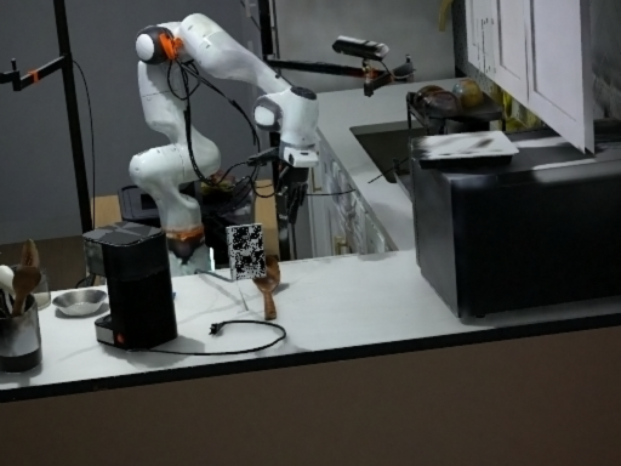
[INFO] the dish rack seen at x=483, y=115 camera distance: 4.70 metres
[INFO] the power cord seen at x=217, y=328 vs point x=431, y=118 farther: point x=431, y=118
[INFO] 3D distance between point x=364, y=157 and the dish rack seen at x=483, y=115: 0.69 metres
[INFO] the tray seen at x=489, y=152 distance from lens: 3.81 metres
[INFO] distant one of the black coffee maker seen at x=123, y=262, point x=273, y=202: point x=273, y=202
